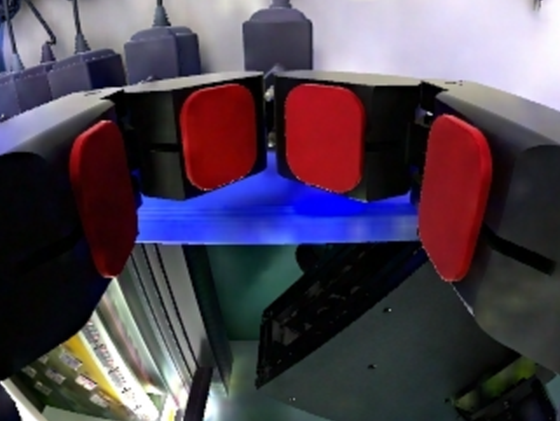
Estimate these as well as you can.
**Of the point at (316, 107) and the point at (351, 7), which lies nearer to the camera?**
The point at (316, 107)

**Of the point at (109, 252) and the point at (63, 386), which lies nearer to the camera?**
The point at (109, 252)

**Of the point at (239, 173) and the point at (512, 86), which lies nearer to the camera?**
The point at (239, 173)

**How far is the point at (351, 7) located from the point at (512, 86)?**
139 mm

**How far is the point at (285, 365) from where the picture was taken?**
501 mm

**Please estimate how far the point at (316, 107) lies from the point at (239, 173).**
38 mm

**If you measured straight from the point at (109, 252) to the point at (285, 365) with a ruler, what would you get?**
485 mm

